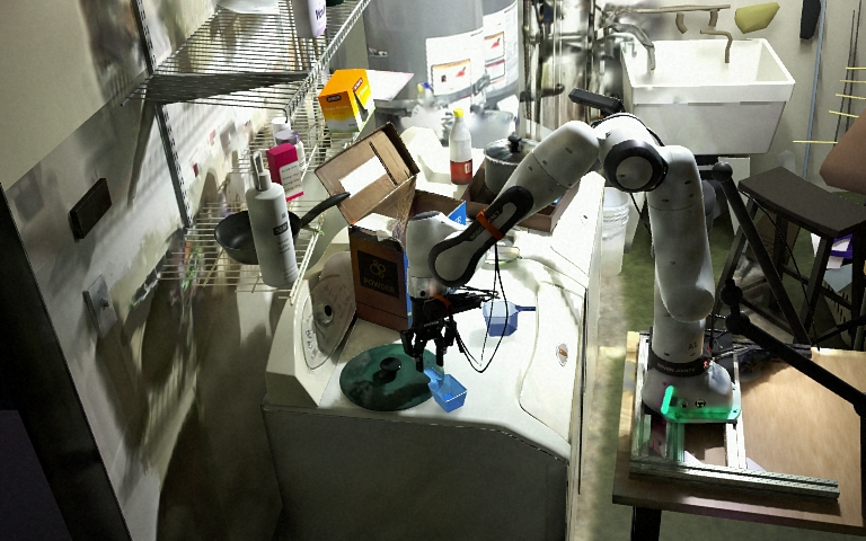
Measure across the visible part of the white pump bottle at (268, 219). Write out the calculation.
Actual span ≈ 7.7 cm
Opposite edges: (250, 223), (288, 215)
Span in pixels = √((288 − 250)² + (223 − 215)²) = 39 px
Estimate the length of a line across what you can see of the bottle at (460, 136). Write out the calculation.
Actual span ≈ 25.1 cm
Opposite edges: (460, 108), (460, 184)
Span in pixels = 184 − 108 = 76 px
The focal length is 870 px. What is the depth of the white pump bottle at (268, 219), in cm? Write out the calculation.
Distance = focal length × actual span / span in pixels = 870 × 7.7 / 39 = 171.8 cm
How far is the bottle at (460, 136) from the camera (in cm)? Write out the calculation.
Distance = focal length × actual span / span in pixels = 870 × 25.1 / 76 = 287.3 cm
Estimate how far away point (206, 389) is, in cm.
221.1
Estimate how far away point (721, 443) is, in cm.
196.1
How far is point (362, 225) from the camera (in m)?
2.088
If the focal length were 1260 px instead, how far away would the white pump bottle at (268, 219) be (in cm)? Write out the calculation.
Distance = focal length × actual span / span in pixels = 1260 × 7.7 / 39 = 248.8 cm
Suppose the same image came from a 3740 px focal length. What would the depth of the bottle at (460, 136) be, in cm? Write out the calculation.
Distance = focal length × actual span / span in pixels = 3740 × 25.1 / 76 = 1235.2 cm
